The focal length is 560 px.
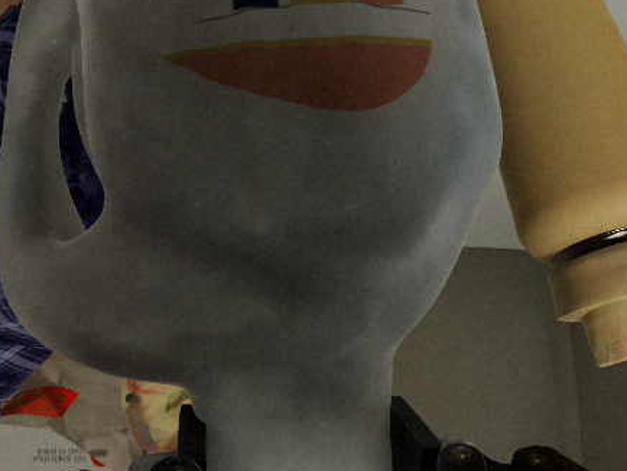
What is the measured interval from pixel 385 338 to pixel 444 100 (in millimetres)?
62

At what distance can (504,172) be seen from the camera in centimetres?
26.6

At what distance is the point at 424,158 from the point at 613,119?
0.457 feet

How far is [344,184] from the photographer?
131mm

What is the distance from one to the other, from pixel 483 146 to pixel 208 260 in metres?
0.079

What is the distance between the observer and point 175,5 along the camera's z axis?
14.9 centimetres

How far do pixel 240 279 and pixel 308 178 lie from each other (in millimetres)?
31

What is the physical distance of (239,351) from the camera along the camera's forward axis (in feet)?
0.442

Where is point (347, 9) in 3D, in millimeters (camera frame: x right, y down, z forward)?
(11, -61, 146)

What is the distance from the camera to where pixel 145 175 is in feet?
0.465

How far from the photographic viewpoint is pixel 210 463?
136mm

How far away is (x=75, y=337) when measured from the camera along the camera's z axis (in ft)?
0.456

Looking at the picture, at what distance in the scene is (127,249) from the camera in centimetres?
14.9

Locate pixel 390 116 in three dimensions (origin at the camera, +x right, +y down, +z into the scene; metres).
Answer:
(0.020, -0.029, 0.137)

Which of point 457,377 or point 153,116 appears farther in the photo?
point 457,377

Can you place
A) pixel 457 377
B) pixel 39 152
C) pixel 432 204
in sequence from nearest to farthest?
pixel 432 204
pixel 39 152
pixel 457 377
